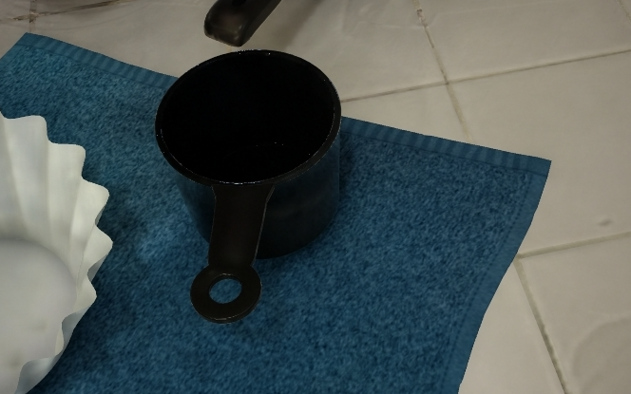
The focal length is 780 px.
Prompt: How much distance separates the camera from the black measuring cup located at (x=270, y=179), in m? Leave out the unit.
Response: 0.303

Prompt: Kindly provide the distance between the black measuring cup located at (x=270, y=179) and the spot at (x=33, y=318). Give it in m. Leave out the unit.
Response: 0.128

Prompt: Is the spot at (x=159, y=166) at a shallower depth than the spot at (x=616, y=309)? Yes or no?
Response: No.

